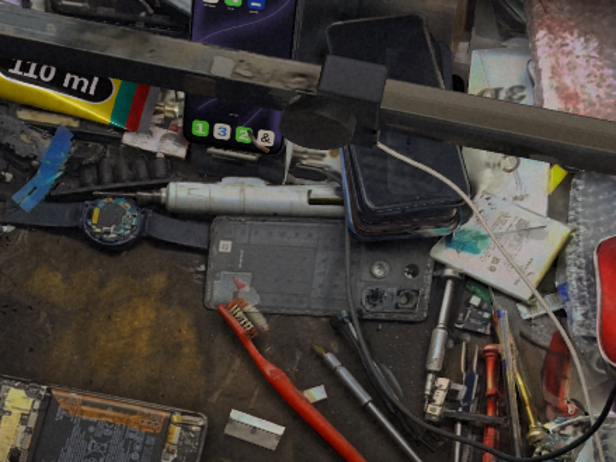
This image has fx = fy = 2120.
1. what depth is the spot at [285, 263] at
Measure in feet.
5.0 feet, roughly.
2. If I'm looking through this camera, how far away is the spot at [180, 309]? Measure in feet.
I'd estimate 4.9 feet.
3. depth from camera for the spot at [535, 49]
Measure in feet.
5.0 feet.
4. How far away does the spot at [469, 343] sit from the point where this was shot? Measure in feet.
I'd say 4.9 feet.
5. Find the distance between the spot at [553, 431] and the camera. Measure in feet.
Approximately 4.8 feet.
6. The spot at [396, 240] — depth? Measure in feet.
That's 5.0 feet.
